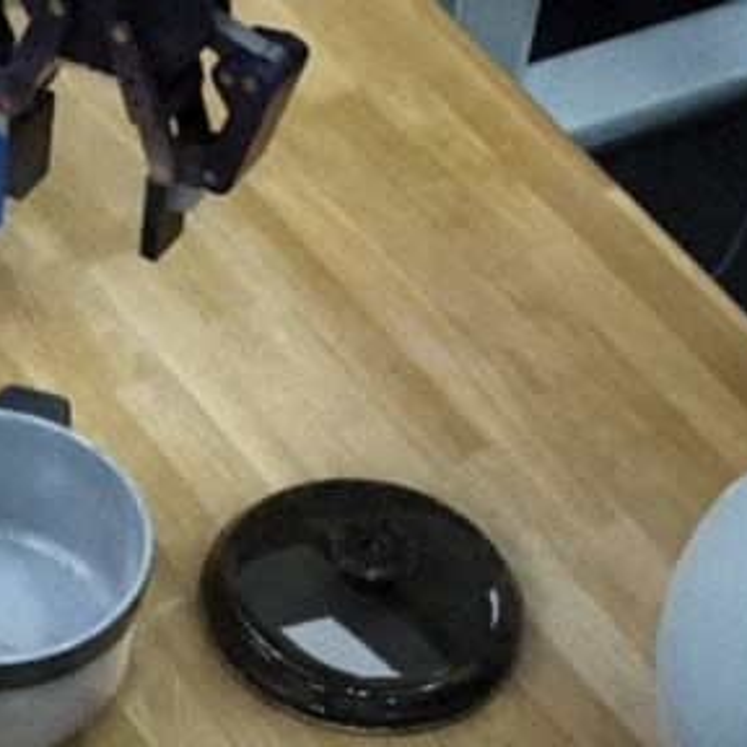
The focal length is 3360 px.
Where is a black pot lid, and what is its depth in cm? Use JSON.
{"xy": [372, 652], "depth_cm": 122.4}
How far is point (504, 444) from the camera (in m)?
1.332
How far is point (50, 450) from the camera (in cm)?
123.8
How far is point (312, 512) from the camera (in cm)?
127.2
